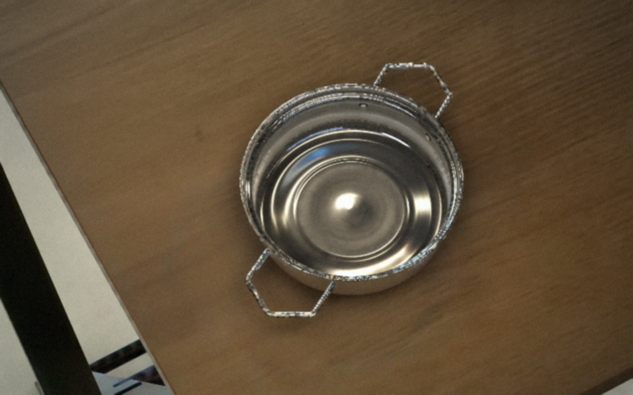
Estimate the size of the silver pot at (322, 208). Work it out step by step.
Physical size ~ 9.9 cm
Edges: (250, 224), (459, 153)
Size in the image = sqrt((459 - 250)**2 + (224 - 153)**2) = 221 px
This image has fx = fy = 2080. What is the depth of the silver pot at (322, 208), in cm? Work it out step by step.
Depth = focal length * physical size / size in the image = 2080 * 9.9 / 221 = 93.2 cm
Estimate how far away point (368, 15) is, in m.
1.003
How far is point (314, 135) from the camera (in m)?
0.970
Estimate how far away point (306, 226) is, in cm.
94.9
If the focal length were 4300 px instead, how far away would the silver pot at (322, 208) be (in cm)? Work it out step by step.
Depth = focal length * physical size / size in the image = 4300 * 9.9 / 221 = 192.6 cm
